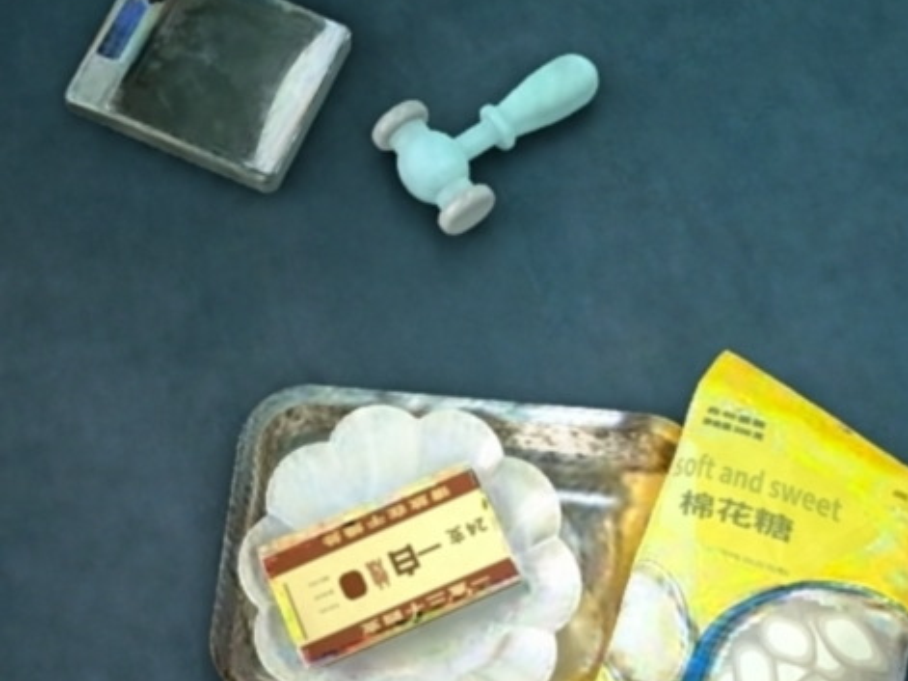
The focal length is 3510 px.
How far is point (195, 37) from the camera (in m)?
1.917
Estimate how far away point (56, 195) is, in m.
1.898
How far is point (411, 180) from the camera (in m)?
1.884
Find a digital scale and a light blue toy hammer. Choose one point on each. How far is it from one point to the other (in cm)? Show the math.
Digital scale: pixel (220, 81), depth ≈ 190.8 cm
Light blue toy hammer: pixel (442, 163), depth ≈ 187.8 cm
Offset across the image ≈ 13.1 cm
Depth offset = 190.8 - 187.8 = 3.0 cm
Total distance = √(offset across the image² + depth offset²) = √(13.1² + 3.0²) = 13.4 cm
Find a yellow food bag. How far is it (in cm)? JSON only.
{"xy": [768, 566], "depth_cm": 177.7}
